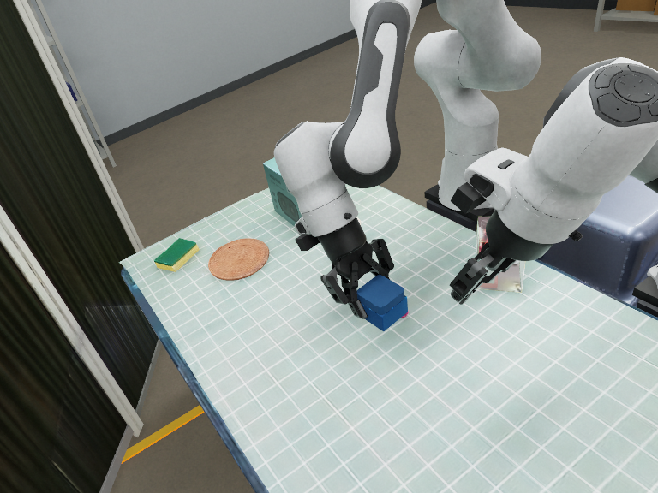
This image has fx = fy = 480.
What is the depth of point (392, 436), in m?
0.76
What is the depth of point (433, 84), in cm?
104.3
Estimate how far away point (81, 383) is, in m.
1.47
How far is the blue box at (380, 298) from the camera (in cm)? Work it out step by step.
True size ≈ 8.3 cm
Edges: (367, 281), (397, 320)
Size in the image = √((397 - 367)² + (320 - 281)²) = 49 px
Depth = focal length · true size / size in the image = 480 · 8.3 / 49 = 81.3 cm
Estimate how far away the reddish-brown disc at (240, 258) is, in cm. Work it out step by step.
True size ≈ 15.7 cm
Edges: (209, 269), (269, 249)
Size in the image = √((269 - 209)² + (269 - 249)²) = 63 px
Depth = focal length · true size / size in the image = 480 · 15.7 / 63 = 119.6 cm
